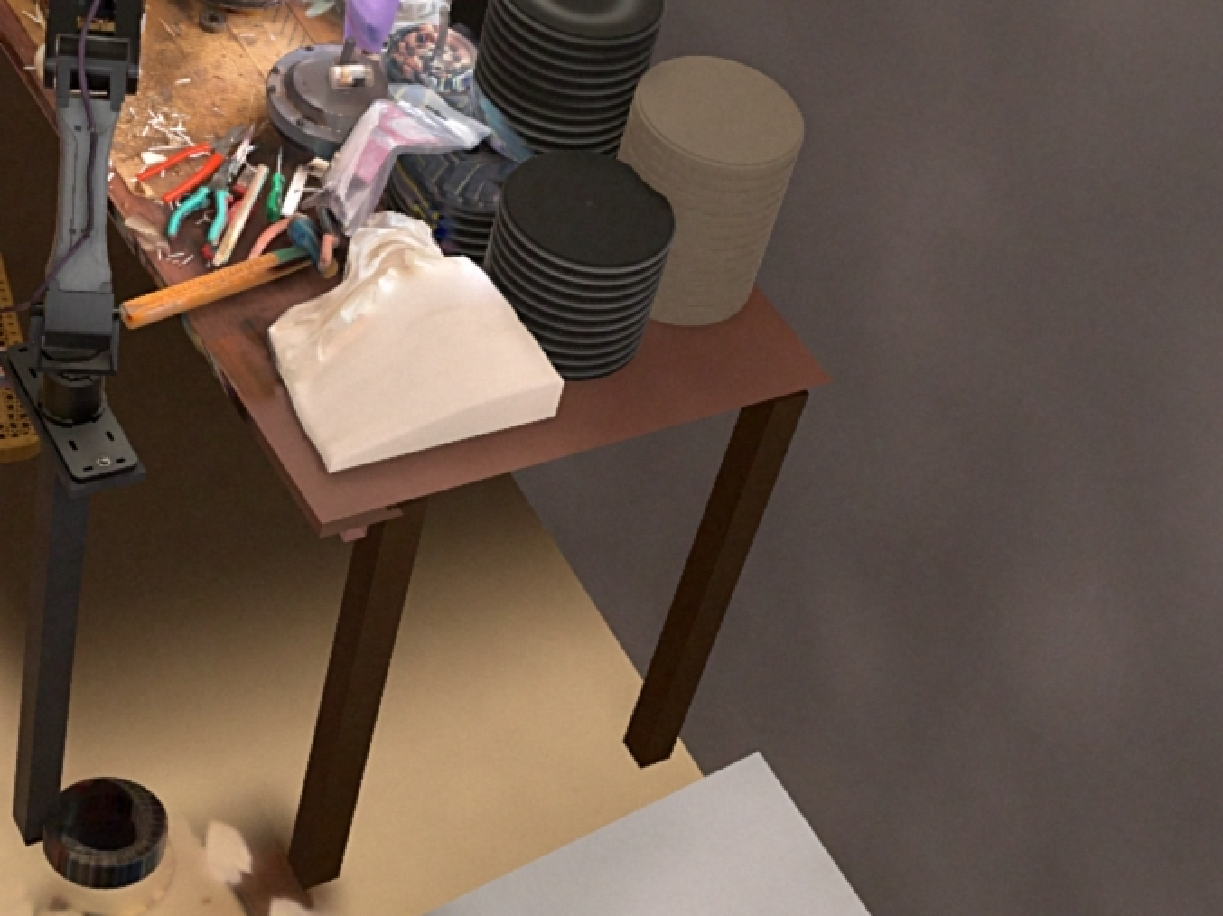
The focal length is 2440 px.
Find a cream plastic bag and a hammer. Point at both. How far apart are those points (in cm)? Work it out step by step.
Cream plastic bag: pixel (436, 376), depth ≈ 264.5 cm
Hammer: pixel (304, 235), depth ≈ 279.7 cm
Gap in the image plane ≈ 23.3 cm
Depth gap = 279.7 - 264.5 = 15.2 cm
Total distance = sqrt(gap in the image plane^2 + depth gap^2) = sqrt(23.3^2 + 15.2^2) = 27.8 cm
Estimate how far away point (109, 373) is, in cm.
249.4
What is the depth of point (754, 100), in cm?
281.7
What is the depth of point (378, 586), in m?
2.705
